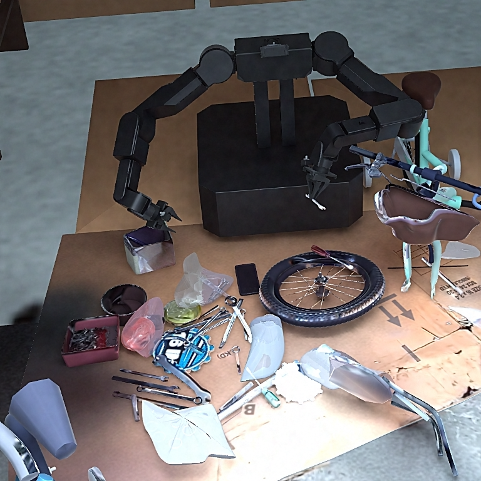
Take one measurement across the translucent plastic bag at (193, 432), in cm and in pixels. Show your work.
Real size ≈ 23.1 cm
Edge pixels: (147, 432), (224, 432)
Size in pixels = 224 − 147 = 77 px
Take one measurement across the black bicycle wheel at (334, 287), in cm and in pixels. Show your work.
Real size ≈ 43.2 cm
Edge pixels: (259, 295), (385, 282)
Size in pixels = √((385 − 259)² + (295 − 282)²) = 127 px
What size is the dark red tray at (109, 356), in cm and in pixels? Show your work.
Real size ≈ 18.9 cm
Edge pixels: (62, 344), (119, 337)
Size in pixels = √((119 − 62)² + (344 − 337)²) = 57 px
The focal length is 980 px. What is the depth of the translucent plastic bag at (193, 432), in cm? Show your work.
Depth = focal length × real size / size in pixels = 980 × 23.1 / 77 = 294.0 cm
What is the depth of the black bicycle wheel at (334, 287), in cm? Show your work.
Depth = focal length × real size / size in pixels = 980 × 43.2 / 127 = 333.4 cm
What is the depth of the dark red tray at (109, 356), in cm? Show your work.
Depth = focal length × real size / size in pixels = 980 × 18.9 / 57 = 324.9 cm
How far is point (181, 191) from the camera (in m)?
3.984
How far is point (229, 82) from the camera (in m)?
4.624
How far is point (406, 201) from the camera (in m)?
3.187
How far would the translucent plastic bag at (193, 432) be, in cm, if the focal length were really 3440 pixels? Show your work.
Depth = focal length × real size / size in pixels = 3440 × 23.1 / 77 = 1032.0 cm
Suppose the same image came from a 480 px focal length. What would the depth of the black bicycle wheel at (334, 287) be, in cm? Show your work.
Depth = focal length × real size / size in pixels = 480 × 43.2 / 127 = 163.3 cm
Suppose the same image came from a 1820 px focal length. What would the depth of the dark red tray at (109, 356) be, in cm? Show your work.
Depth = focal length × real size / size in pixels = 1820 × 18.9 / 57 = 603.5 cm
